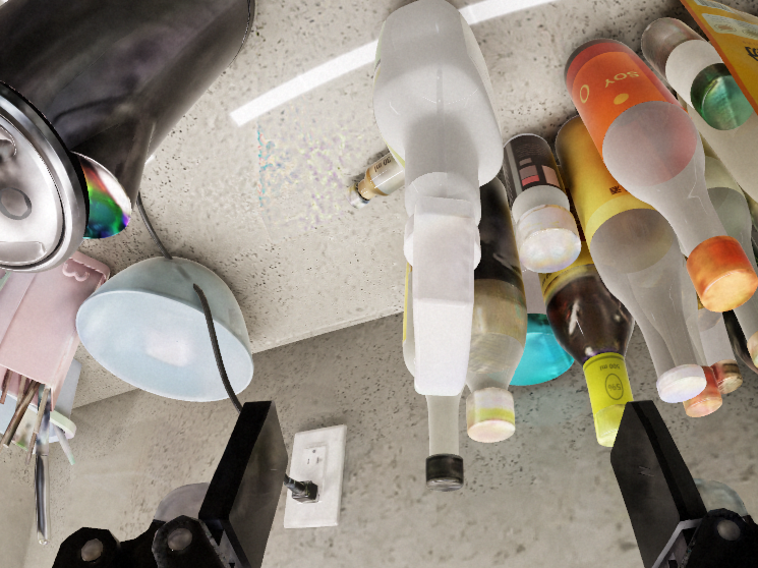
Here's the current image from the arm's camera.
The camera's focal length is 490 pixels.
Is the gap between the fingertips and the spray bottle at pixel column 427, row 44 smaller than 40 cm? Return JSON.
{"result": true}
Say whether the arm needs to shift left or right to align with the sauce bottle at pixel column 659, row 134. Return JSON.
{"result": "right"}
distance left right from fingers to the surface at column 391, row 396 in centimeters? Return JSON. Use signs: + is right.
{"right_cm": -5}
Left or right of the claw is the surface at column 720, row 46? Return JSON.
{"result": "right"}
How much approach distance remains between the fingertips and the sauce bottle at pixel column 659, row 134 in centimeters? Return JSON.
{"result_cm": 16}
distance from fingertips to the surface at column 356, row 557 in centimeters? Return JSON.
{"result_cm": 37}
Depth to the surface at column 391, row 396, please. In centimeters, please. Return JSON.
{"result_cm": 53}
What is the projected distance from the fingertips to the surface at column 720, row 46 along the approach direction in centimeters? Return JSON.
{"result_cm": 20}
